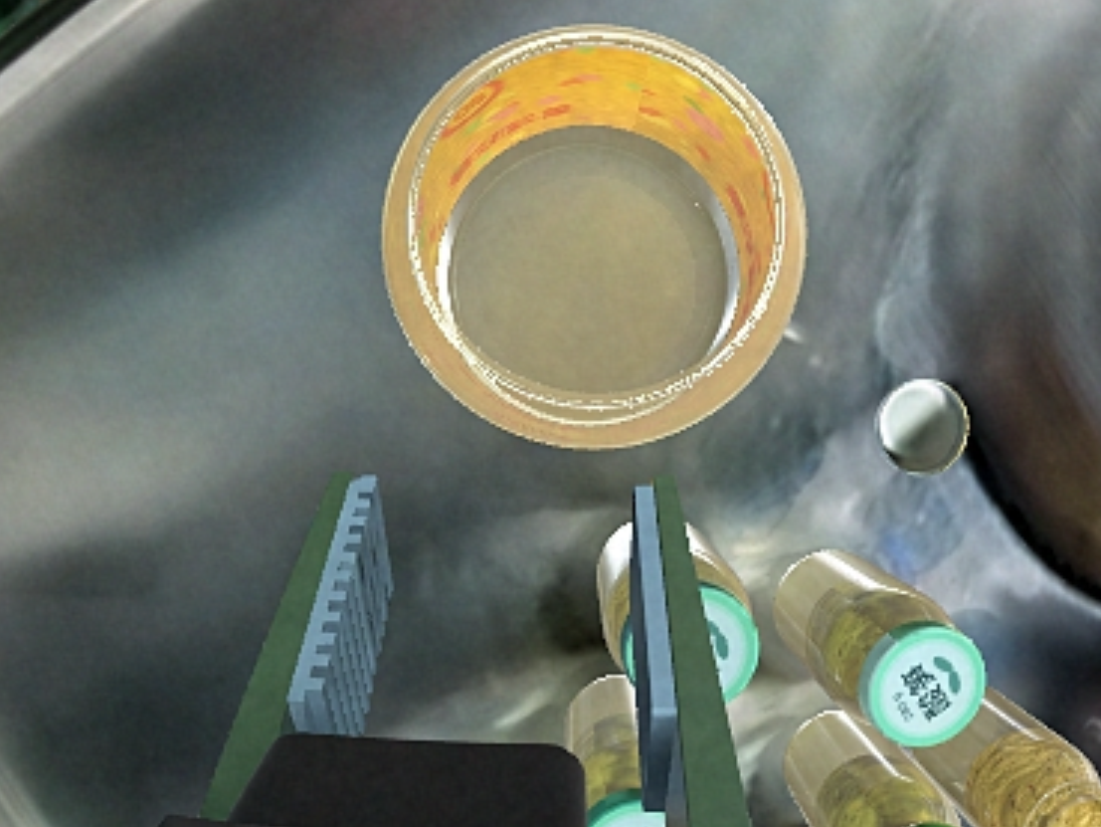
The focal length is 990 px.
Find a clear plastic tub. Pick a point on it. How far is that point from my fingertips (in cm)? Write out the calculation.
Where the fingertips would meet: at (504, 537), depth ≈ 15.5 cm
Clear plastic tub: at (589, 279), depth ≈ 51.8 cm
Forward = object depth − fingertip depth = 51.8 − 15.5 = 36.3 cm
Right of the fingertips ≈ 2.0 cm
Down from the fingertips ≈ -4.6 cm
Straight-line distance = √(forward² + right² + down²) = √(36.3² + 2.0² + (-4.6)²) = 36.6 cm
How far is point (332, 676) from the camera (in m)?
0.12
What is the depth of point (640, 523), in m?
0.14
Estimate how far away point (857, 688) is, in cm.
35.8
